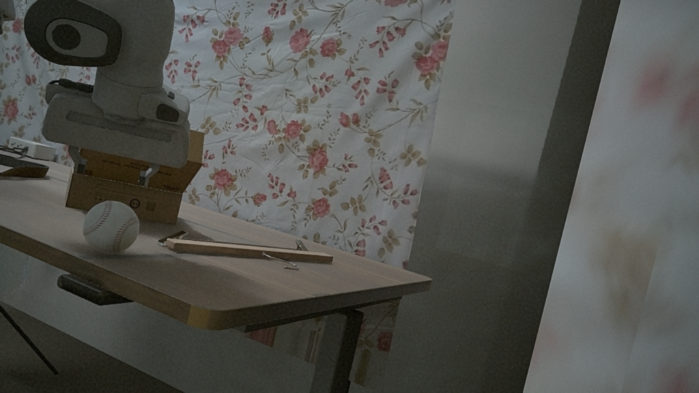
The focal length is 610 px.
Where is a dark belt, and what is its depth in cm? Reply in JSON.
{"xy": [28, 167], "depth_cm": 138.8}
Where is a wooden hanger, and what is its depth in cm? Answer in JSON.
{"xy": [173, 240], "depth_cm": 96.3}
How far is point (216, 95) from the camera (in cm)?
167.4
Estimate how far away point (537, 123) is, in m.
1.956
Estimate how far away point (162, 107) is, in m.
0.843
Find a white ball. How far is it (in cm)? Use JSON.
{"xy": [104, 236], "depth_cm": 79.6}
